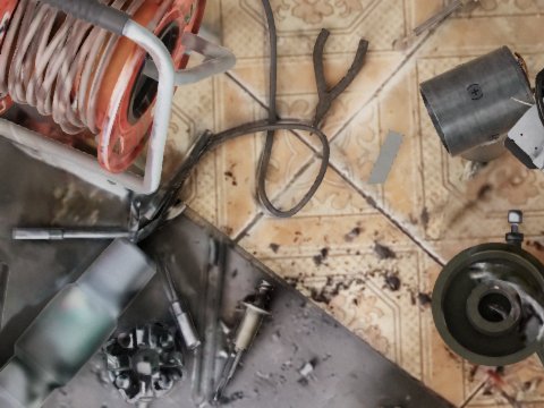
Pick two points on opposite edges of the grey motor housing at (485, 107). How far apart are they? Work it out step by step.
Actual size ≈ 8.4 cm
Opposite edges: (465, 62), (498, 136)
Size in the image = sqrt((498 - 465)^2 + (136 - 62)^2) = 81 px
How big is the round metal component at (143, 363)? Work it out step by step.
Actual size ≈ 8.3 cm
Opposite edges: (111, 380), (181, 345)
Size in the image = sqrt((181 - 111)^2 + (380 - 345)^2) = 78 px
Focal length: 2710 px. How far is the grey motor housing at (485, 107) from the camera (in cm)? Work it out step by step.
Depth = focal length * actual size / size in the image = 2710 * 8.4 / 81 = 281.0 cm
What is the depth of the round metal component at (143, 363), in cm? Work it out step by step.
Depth = focal length * actual size / size in the image = 2710 * 8.3 / 78 = 288.4 cm
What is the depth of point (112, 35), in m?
2.744
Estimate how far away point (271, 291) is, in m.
2.923
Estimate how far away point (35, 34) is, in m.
2.756
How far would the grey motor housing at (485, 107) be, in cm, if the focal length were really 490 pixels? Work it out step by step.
Depth = focal length * actual size / size in the image = 490 * 8.4 / 81 = 50.8 cm
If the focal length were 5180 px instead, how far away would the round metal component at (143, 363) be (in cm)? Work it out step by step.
Depth = focal length * actual size / size in the image = 5180 * 8.3 / 78 = 551.2 cm
